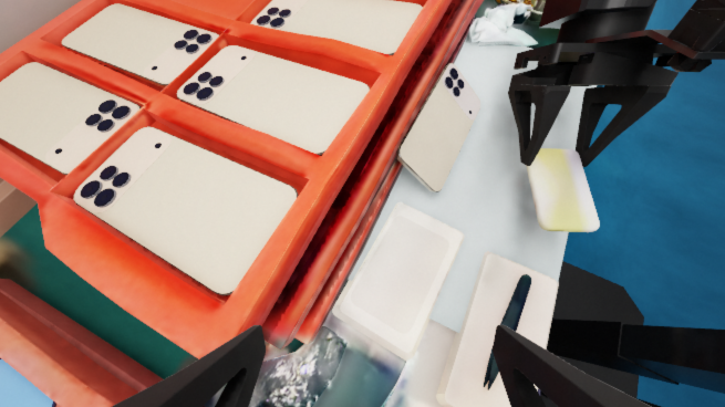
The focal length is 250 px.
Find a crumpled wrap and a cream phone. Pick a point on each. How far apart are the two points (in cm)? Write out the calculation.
Crumpled wrap: pixel (289, 397), depth ≈ 22.3 cm
Cream phone: pixel (310, 108), depth ≈ 19.6 cm
Offset across the image ≈ 25.0 cm
Depth offset = 22.3 - 19.6 = 2.7 cm
Distance = √(offset across the image² + depth offset²) = √(25.0² + 2.7²) = 25.1 cm
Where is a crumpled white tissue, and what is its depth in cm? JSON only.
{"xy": [504, 18], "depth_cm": 42.7}
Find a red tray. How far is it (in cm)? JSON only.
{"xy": [115, 367], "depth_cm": 23.1}
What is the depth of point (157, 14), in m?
0.272
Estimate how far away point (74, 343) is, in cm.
23.9
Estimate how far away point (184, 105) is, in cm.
20.8
